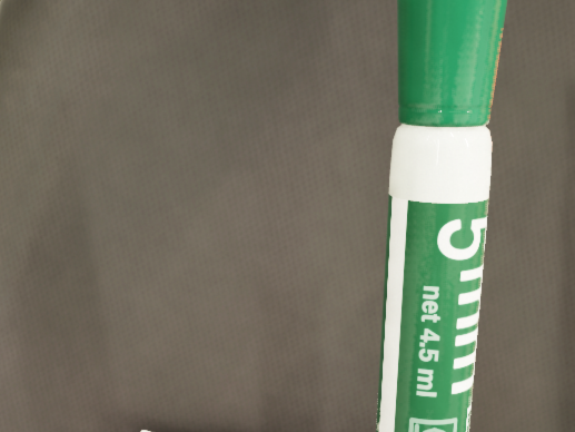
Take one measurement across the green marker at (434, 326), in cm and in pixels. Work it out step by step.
Actual span ≈ 1.7 cm
Edges: (381, 323), (478, 329)
Span in the image = √((478 − 381)² + (329 − 323)²) = 97 px
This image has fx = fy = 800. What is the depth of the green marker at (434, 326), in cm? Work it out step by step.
Depth = focal length × actual span ÷ span in the image = 800 × 1.7 ÷ 97 = 14.0 cm
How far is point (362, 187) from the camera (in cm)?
22.9
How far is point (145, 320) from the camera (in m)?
0.24
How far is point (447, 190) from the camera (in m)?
0.14
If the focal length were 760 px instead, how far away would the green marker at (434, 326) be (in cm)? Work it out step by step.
Depth = focal length × actual span ÷ span in the image = 760 × 1.7 ÷ 97 = 13.3 cm
